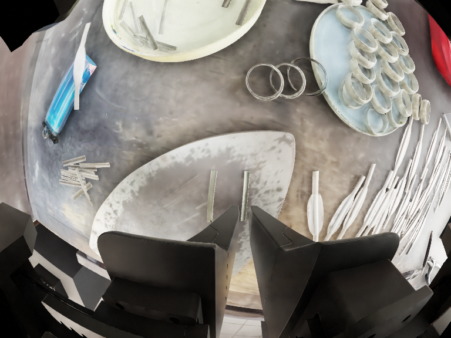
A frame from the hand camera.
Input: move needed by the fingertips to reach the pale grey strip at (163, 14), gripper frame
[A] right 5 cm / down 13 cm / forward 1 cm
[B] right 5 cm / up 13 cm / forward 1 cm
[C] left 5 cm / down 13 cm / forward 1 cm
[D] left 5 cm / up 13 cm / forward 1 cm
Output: [D]
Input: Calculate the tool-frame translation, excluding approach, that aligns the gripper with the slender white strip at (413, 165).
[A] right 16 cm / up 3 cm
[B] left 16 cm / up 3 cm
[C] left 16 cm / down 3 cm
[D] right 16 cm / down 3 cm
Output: [A]
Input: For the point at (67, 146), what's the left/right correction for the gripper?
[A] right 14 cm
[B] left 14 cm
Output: [B]
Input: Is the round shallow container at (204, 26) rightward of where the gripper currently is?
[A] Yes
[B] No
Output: [B]
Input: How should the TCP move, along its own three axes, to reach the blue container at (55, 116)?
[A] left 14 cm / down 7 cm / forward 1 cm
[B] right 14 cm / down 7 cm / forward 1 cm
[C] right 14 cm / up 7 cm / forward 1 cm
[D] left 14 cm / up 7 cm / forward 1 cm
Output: [D]
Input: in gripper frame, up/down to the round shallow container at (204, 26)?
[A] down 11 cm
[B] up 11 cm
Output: [B]
